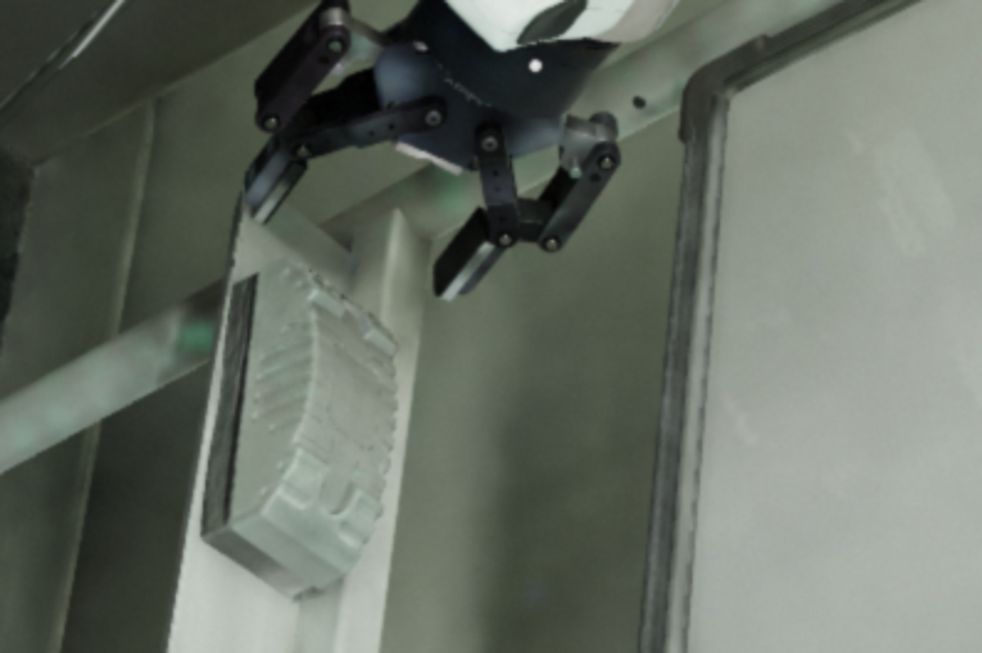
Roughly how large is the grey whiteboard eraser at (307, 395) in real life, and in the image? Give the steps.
Actual size ≈ 13.6 cm
Endpoints: (281, 593), (323, 277)
Apparent size = sqrt((323 - 281)^2 + (593 - 277)^2) = 319 px
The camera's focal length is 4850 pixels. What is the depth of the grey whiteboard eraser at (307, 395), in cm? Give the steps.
Distance = focal length * actual size / apparent size = 4850 * 13.6 / 319 = 206.8 cm
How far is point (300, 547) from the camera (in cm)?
200.0
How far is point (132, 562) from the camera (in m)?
2.752
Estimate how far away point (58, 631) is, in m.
2.758
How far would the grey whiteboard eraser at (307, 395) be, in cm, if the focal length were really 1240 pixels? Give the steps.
Distance = focal length * actual size / apparent size = 1240 * 13.6 / 319 = 52.9 cm
